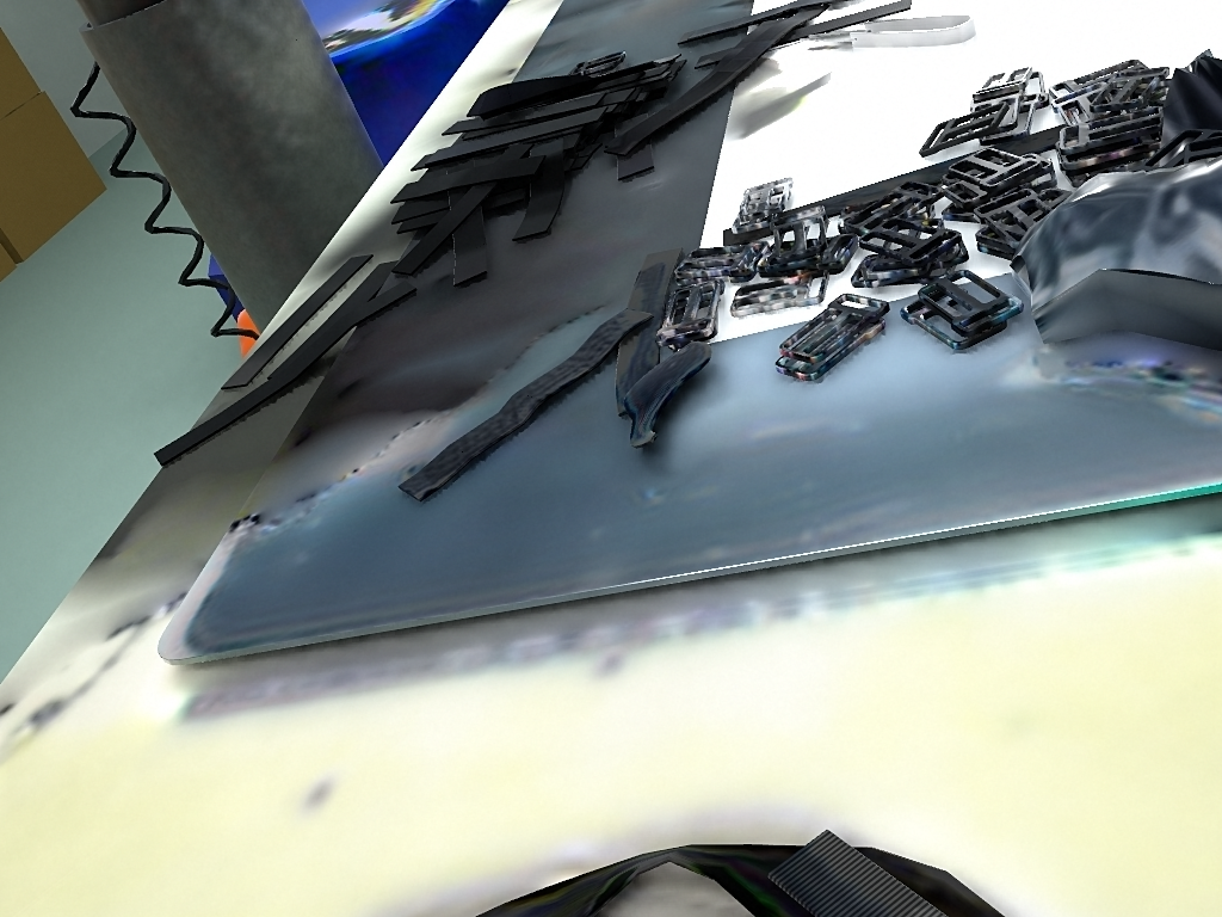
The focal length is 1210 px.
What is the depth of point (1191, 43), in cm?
48.6
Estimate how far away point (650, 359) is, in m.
0.433
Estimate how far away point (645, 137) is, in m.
0.613
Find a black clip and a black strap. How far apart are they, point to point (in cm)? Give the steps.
Black clip: at (864, 319), depth ~ 39.5 cm
Black strap: at (467, 447), depth ~ 42.8 cm
Offset across the image ~ 14.1 cm
Depth offset = 42.8 - 39.5 = 3.3 cm
Distance = sqrt(offset across the image**2 + depth offset**2) = sqrt(14.1**2 + 3.3**2) = 14.5 cm
